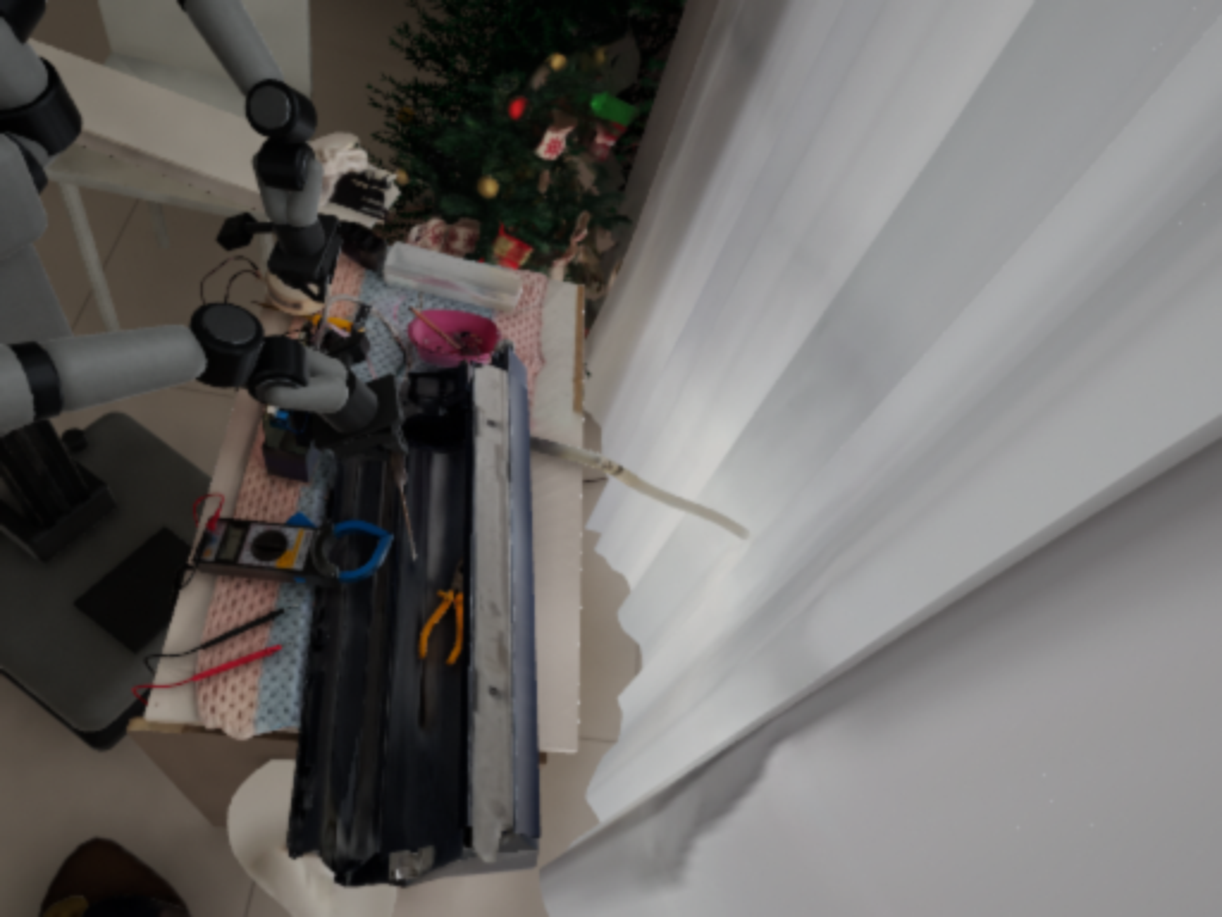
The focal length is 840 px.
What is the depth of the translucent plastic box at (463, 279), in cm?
128.7
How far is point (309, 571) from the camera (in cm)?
100.1
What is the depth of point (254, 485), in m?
1.099
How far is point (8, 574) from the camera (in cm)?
148.6
